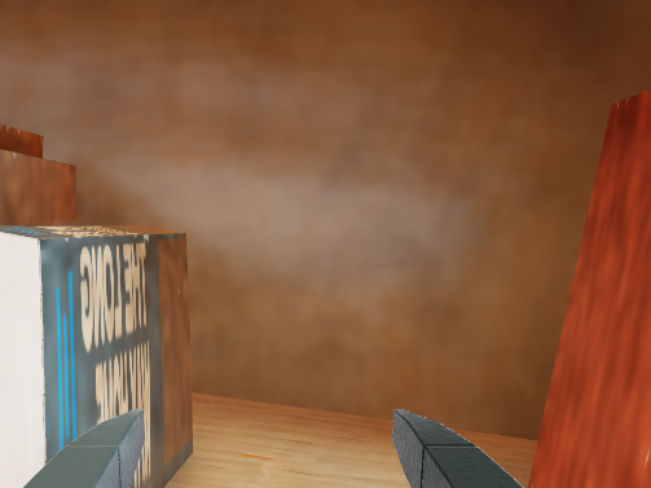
The lateral correction needed for point (232, 128) is to the left.
The approach depth from the fingertips to point (599, 400) is about 12 cm.
Centering the tool tip on point (599, 400) calls for a sideways translation of 14 cm to the right.
